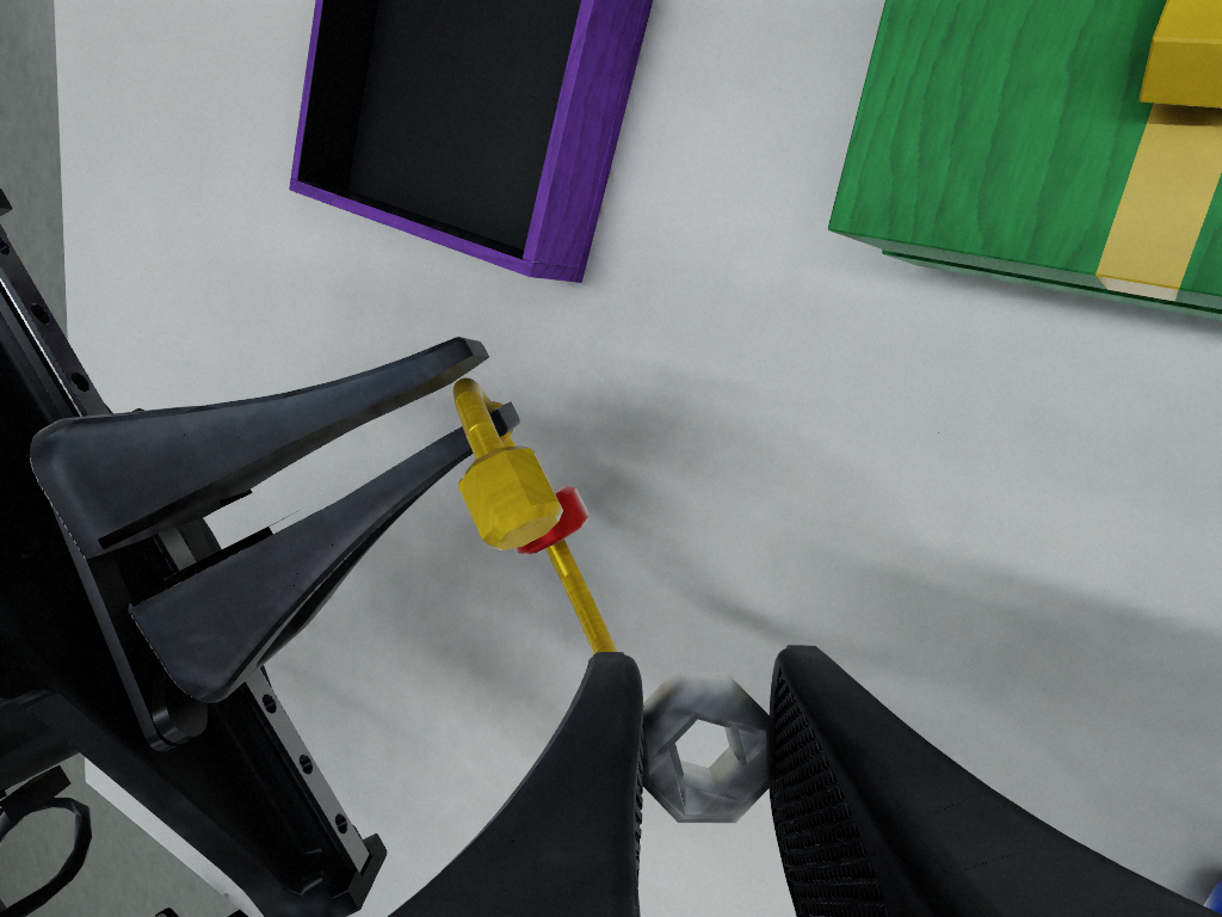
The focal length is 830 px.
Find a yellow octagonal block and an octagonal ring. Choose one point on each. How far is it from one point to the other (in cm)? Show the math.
Yellow octagonal block: at (498, 497), depth ≈ 12.5 cm
Octagonal ring: at (717, 804), depth ≈ 10.5 cm
Difference across the image ≈ 4.9 cm
Depth difference = 12.5 − 10.5 = 2.0 cm
Total distance = √(difference across the image² + depth difference²) = √(4.9² + 2.0²) = 5.3 cm
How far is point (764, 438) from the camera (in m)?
0.211
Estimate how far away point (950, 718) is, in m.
0.193
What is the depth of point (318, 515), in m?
0.149
